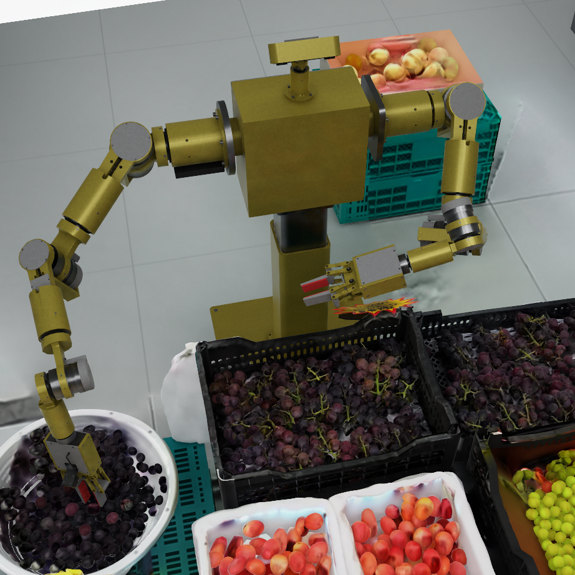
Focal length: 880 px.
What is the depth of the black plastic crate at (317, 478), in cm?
202.1
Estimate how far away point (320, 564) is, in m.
1.763
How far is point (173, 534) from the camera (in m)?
2.197
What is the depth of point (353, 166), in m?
2.134
